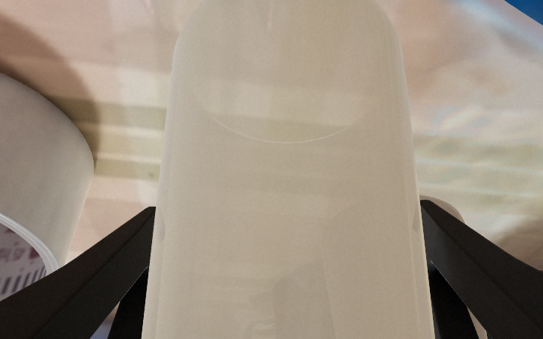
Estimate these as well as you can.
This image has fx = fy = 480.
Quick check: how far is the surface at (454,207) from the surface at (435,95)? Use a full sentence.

distance from the surface at (454,207) to the surface at (435,95) is roughly 7.1 cm

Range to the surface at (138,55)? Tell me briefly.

The depth of the surface at (138,55) is 15.2 cm.

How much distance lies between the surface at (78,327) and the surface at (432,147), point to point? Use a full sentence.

The distance from the surface at (78,327) to the surface at (432,147) is 14.6 cm.

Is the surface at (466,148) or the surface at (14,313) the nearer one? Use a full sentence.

For the surface at (466,148) versus the surface at (14,313), closer to the camera is the surface at (14,313).

